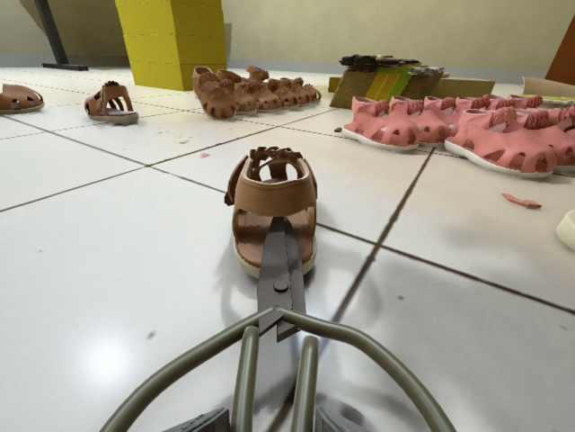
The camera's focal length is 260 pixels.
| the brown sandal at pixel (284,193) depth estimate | 14.5 centimetres |
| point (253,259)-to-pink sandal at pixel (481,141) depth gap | 21.1 centimetres |
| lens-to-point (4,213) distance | 23.7 centimetres |
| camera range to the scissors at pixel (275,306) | 12.1 centimetres |
